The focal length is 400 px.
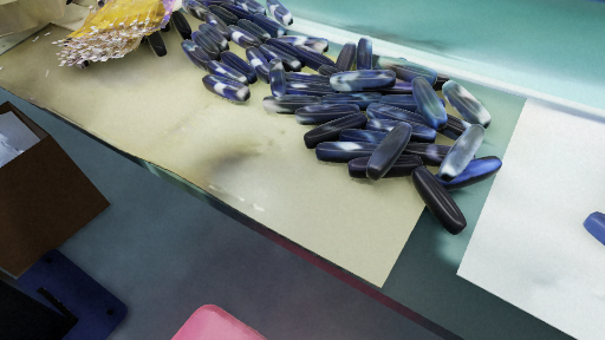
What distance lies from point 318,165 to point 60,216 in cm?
118.4

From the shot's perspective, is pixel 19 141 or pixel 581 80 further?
pixel 19 141

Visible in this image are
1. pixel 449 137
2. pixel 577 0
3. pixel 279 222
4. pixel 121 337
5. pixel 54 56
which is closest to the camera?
pixel 279 222

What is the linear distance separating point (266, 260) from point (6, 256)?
0.848m

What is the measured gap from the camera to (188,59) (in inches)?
31.58

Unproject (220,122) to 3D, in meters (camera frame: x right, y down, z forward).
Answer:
(-0.141, -0.082, 0.679)

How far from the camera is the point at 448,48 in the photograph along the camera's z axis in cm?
75.2

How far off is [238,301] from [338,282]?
0.321m

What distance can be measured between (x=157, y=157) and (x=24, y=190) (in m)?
0.878

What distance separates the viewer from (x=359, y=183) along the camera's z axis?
57.0 cm

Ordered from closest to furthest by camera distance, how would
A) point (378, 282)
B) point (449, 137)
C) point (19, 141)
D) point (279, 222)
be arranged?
point (378, 282)
point (279, 222)
point (449, 137)
point (19, 141)

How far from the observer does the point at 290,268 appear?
1293 millimetres

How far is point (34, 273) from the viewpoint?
1.350m

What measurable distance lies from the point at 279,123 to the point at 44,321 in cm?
99.6

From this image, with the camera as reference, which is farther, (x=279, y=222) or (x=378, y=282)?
(x=279, y=222)

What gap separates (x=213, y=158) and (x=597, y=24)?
2.490 feet

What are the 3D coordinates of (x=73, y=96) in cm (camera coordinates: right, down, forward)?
(-44.1, -14.2, 76.5)

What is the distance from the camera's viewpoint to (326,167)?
0.595m

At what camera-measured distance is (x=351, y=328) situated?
1.158 m

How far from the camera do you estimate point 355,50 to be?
2.418ft

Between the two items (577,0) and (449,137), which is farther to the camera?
(577,0)

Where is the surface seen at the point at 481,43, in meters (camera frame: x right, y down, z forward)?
(0.340, -0.241, 0.753)

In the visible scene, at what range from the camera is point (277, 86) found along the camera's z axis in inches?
26.71
